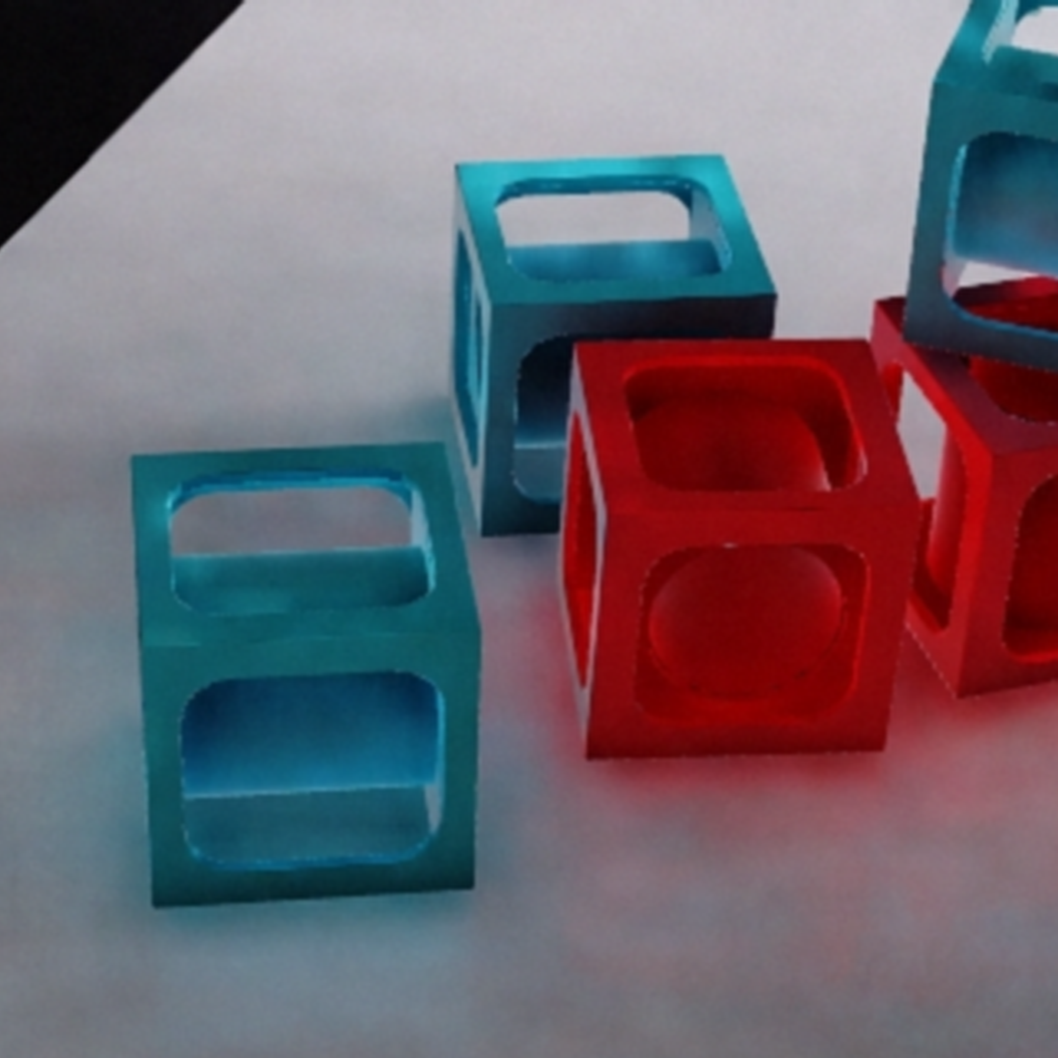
Measure the width of the turquoise cube at 225,674 from the image. Reply in plain English.
Around 0.045 meters across.
Of the turquoise cube at 225,674 and the red cube at 792,585, which has the smaller depth? Reply in plain English.
The nearer one is the turquoise cube.
What's the 3D distance the turquoise cube at 225,674 to the red cube at 792,585? Reply in plain English.
Straight line: 0.103 meters.
Please tell me how long the turquoise cube at 225,674 is. Reply in plain English.
Best guess, 0.063 meters.
